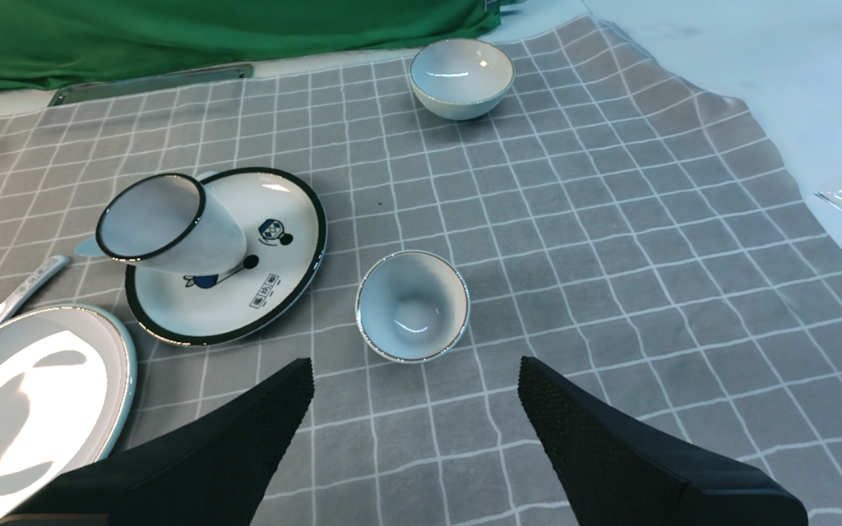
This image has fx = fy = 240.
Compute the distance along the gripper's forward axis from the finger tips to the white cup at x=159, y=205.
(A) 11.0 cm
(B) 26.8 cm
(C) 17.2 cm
A
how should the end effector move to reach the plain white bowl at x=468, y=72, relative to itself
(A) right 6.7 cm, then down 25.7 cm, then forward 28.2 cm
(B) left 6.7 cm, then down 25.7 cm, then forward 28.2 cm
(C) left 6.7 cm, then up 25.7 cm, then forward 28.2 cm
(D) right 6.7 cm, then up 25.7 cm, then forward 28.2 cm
D
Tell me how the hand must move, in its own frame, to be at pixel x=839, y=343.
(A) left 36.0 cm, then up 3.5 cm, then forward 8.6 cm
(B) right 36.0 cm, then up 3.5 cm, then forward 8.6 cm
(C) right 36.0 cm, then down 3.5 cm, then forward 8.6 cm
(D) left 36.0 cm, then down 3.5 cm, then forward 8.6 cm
C
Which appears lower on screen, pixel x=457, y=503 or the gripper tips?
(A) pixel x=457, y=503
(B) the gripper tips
A
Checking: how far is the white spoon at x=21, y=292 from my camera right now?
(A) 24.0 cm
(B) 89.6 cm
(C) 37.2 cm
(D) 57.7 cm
A
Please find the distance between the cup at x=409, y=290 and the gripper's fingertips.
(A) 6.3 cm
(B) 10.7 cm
B
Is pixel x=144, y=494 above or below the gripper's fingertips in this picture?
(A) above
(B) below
B
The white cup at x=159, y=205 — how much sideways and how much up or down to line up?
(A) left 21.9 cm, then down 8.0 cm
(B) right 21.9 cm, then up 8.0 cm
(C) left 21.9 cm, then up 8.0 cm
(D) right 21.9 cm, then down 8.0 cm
C
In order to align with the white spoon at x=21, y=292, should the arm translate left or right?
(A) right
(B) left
B
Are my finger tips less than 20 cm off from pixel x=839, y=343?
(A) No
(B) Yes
A
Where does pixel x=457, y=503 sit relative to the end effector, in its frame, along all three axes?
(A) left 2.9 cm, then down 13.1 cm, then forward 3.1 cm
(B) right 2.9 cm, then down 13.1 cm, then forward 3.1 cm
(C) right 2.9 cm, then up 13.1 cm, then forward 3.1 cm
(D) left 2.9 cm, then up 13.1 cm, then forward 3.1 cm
B
